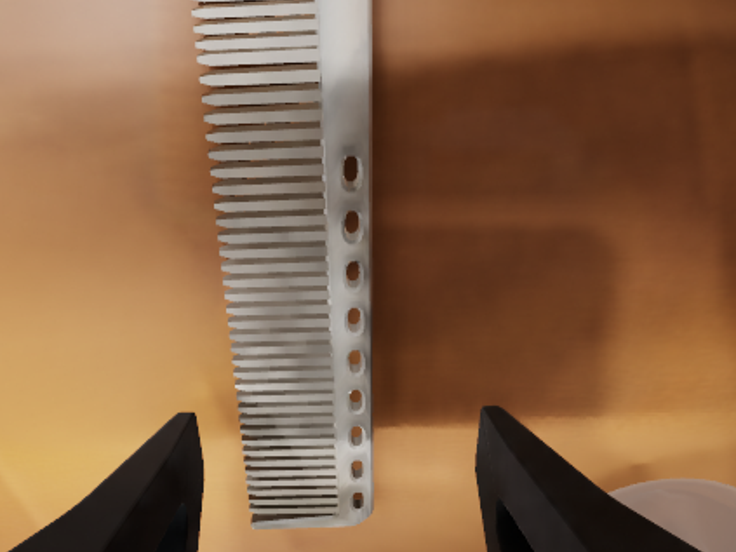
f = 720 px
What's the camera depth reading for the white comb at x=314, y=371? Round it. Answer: About 6 in
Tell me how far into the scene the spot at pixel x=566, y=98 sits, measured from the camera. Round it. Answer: About 5 in
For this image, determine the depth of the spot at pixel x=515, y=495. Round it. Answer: About 4 in
